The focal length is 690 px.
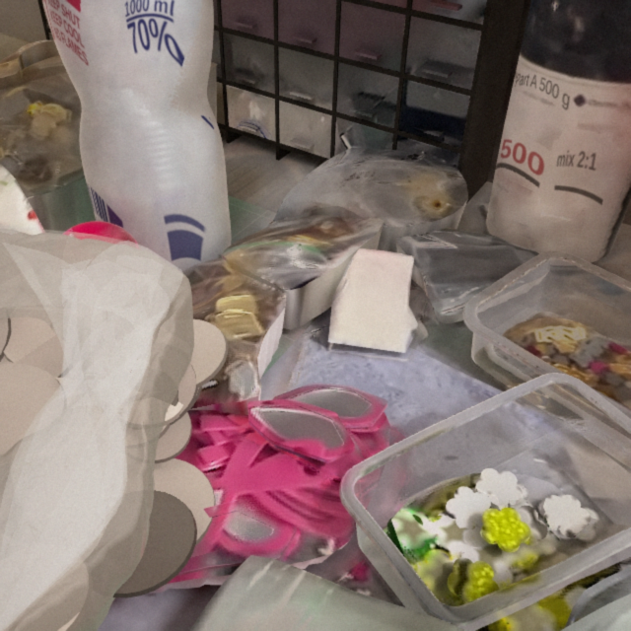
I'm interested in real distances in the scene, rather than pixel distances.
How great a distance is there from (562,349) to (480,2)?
0.217 metres

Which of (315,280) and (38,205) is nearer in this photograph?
(315,280)

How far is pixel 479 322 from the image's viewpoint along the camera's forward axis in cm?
37.6

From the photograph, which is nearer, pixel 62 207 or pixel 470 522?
pixel 470 522

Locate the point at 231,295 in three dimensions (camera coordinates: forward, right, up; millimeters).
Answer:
(383, -47, 11)

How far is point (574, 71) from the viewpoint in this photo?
0.394 m

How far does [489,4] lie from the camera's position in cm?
42.0

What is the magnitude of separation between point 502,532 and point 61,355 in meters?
0.217

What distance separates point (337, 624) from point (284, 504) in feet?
0.214

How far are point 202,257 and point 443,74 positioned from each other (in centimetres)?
19.8

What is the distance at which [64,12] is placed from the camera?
0.335 meters

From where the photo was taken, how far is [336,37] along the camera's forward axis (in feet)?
1.605

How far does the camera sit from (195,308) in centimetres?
38.6

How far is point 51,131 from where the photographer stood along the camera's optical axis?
46.5 cm

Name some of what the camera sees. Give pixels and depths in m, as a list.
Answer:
- clear bag (364, 189): 0.467 m

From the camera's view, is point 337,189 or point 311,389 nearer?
point 311,389

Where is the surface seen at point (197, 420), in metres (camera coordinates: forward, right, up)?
(0.335, -0.057, -0.051)

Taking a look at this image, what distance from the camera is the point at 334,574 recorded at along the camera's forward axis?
0.299 meters
